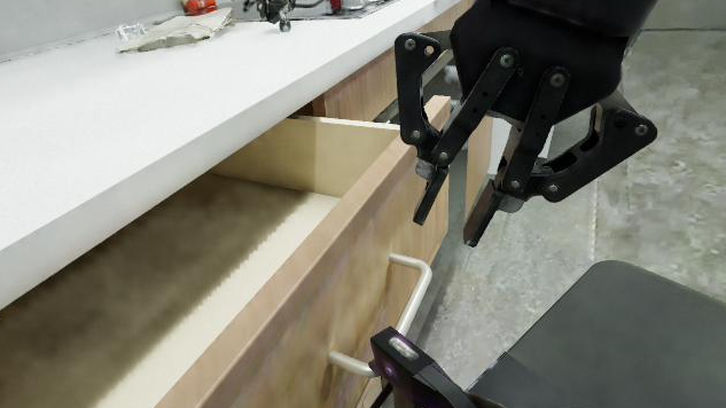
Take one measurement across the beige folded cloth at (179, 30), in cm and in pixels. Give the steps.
Actual size ≈ 18.3 cm
Endpoints: (127, 40), (236, 21)
Size in pixels = sqrt((236 - 127)^2 + (40 - 21)^2) = 111 px
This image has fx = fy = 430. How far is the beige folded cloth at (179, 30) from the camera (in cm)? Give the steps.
Depth = focal length * actual size / size in pixels = 430 * 18.3 / 111 = 70.9 cm
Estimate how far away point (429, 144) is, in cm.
23.7
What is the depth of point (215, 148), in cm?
34.4
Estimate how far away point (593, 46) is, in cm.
20.0
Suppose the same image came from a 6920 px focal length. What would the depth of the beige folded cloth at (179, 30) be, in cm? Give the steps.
Depth = focal length * actual size / size in pixels = 6920 * 18.3 / 111 = 1140.9 cm
